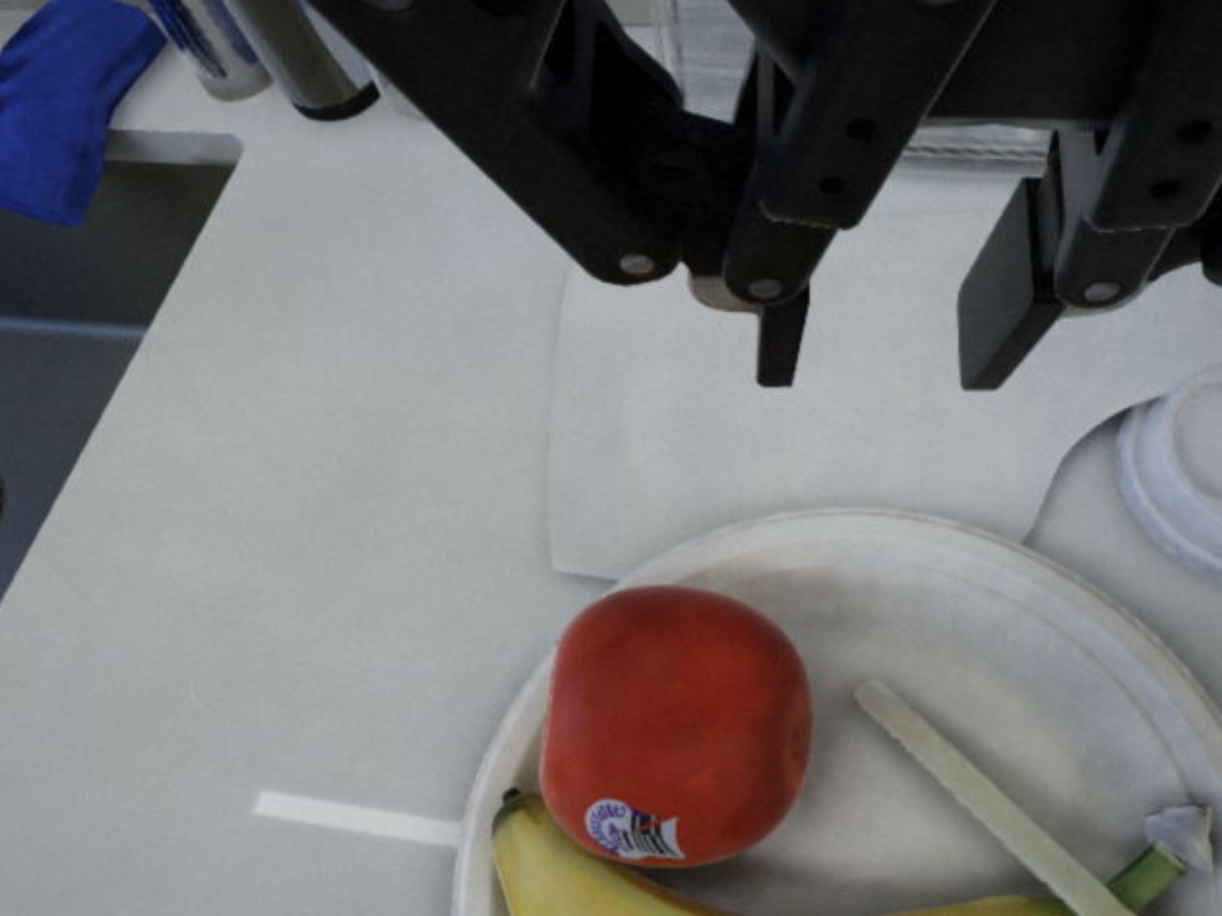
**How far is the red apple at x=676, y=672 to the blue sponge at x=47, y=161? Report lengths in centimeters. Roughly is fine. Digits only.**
42

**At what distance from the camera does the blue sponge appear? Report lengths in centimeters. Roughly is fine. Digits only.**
40

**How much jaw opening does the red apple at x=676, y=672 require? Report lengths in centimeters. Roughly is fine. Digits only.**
7

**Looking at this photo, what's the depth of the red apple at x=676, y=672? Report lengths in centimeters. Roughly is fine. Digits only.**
20

